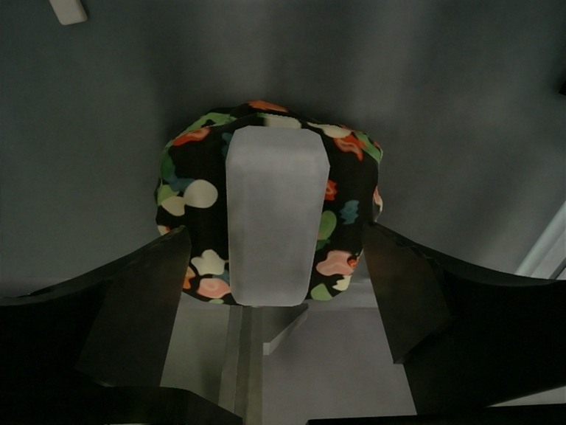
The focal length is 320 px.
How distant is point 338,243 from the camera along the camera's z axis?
178mm

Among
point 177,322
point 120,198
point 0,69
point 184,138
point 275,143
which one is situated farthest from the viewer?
point 177,322

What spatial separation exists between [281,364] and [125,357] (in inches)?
7.39

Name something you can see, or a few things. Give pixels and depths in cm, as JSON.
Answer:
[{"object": "whitish box", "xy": [298, 171], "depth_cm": 11.6}]

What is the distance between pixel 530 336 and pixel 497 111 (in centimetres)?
18.0

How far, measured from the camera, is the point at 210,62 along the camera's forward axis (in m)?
0.17

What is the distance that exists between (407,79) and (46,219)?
25.5 cm

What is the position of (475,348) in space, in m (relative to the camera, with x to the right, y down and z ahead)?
(0.045, 0.032, 0.073)

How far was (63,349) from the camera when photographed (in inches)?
2.76

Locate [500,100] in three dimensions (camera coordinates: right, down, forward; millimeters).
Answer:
(129, -66, 187)

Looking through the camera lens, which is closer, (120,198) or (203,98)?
(203,98)

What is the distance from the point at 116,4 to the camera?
0.15 m

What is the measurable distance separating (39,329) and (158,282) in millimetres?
53

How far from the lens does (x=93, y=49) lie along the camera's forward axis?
163mm

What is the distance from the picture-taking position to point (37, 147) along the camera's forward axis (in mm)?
192

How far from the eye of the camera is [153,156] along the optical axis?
19.9 cm

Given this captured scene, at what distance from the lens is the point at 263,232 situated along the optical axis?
13.1 cm

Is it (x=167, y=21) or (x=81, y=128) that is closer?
(x=167, y=21)
